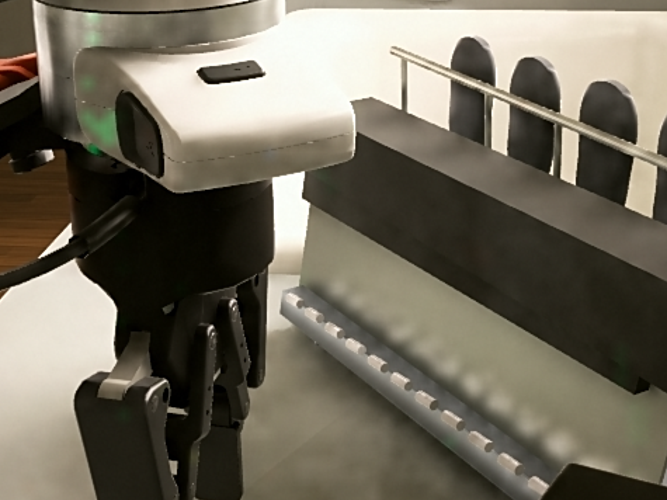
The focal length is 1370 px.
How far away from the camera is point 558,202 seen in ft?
1.802

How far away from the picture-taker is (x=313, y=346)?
757 mm

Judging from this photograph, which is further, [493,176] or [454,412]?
[454,412]

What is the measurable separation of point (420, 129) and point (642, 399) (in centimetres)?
19.1

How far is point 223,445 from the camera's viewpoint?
0.577 m

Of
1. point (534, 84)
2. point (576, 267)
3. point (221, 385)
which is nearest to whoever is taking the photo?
point (576, 267)

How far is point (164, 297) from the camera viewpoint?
48.4 cm

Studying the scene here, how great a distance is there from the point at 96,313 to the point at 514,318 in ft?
1.051

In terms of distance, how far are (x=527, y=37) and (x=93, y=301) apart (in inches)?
26.41

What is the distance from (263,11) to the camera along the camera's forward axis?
460mm

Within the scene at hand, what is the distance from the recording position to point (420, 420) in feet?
2.130

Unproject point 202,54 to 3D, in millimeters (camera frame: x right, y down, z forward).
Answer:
(-42, -64, 446)

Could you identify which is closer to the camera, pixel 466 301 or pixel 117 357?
pixel 117 357

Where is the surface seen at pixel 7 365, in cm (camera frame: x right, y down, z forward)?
(-17.8, 6.3, 74.9)

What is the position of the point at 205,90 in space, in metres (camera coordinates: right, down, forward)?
(-0.040, -0.050, 0.429)

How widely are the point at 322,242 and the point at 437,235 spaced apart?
137 millimetres

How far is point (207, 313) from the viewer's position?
525 mm

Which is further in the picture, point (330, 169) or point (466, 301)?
point (330, 169)

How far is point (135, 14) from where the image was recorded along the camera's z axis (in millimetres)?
439

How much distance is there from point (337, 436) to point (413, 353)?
2.16 inches

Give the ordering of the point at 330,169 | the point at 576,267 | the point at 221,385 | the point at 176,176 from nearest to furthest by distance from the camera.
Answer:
the point at 176,176
the point at 576,267
the point at 221,385
the point at 330,169

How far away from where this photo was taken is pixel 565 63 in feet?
4.431
